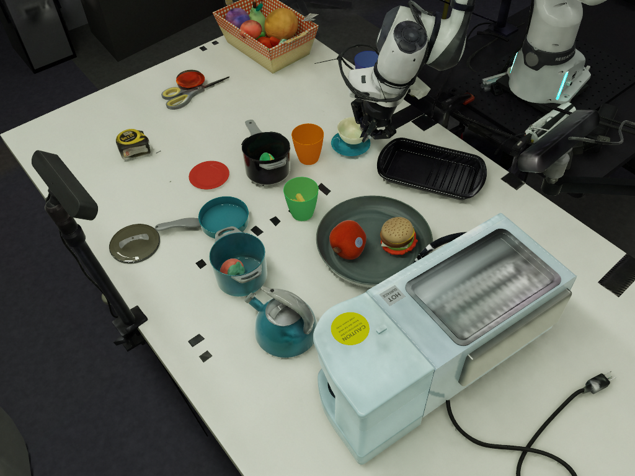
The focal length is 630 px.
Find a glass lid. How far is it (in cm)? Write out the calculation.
Position in the image: (128, 239)
Opposite edges: (109, 252), (159, 235)
Apparent span = sqrt((159 - 109)^2 + (252 - 235)^2) = 53 px
Real span: about 11.2 cm
Depth = focal length * real span / apparent span = 630 * 11.2 / 53 = 133.1 cm
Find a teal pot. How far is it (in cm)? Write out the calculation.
Position in the image: (228, 242)
Opposite edges: (212, 269), (265, 252)
Apparent span = sqrt((265 - 212)^2 + (269 - 252)^2) = 56 px
Real span: about 11.7 cm
Depth = focal length * real span / apparent span = 630 * 11.7 / 56 = 131.6 cm
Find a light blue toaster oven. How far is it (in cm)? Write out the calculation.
Position in the image: (423, 305)
Opposite edges: (321, 404), (543, 247)
Apparent span = sqrt((543 - 321)^2 + (404 - 247)^2) = 272 px
Real span: about 47.8 cm
Depth = focal length * real span / apparent span = 630 * 47.8 / 272 = 110.7 cm
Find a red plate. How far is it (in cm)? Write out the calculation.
Position in the image: (206, 171)
Opposite edges: (188, 178), (229, 171)
Apparent span = sqrt((229 - 188)^2 + (178 - 171)^2) = 42 px
Real span: about 10.0 cm
Depth = focal length * real span / apparent span = 630 * 10.0 / 42 = 150.0 cm
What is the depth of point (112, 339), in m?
2.146
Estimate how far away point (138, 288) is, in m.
1.322
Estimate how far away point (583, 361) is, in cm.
119.0
